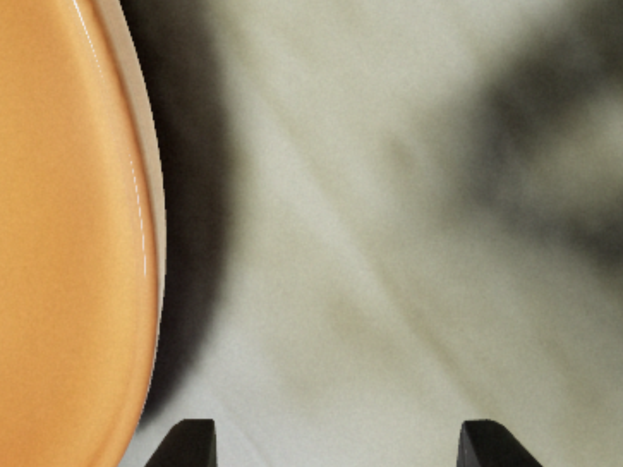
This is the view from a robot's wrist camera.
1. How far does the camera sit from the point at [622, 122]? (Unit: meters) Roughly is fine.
0.11
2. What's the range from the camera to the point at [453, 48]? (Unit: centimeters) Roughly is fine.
12
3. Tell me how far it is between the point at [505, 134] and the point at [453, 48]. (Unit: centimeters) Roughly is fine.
1
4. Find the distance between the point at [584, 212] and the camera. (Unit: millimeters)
121
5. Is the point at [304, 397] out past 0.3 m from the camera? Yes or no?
No
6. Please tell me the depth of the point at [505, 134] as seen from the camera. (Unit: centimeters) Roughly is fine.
12
